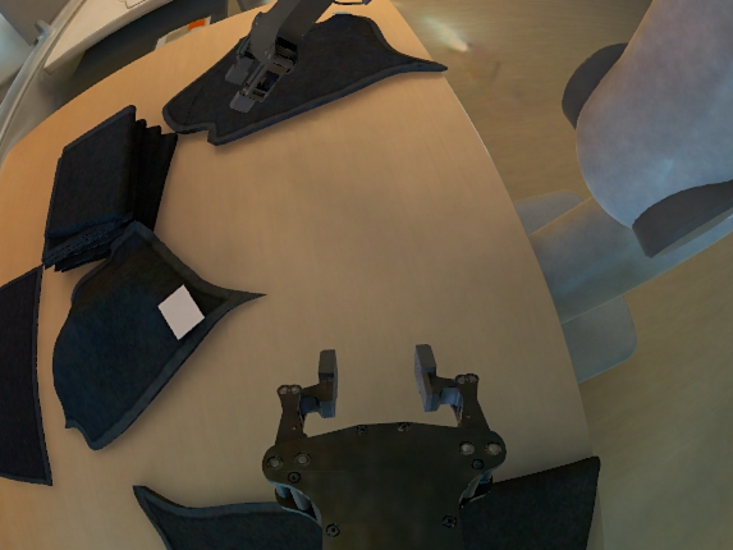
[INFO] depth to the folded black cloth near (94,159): 31.1 centimeters.
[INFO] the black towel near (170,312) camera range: 27.5 centimeters.
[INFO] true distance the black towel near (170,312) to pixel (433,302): 23.0 centimeters.
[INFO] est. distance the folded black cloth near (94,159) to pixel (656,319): 152.6 centimeters.
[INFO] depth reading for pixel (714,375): 83.1 centimeters.
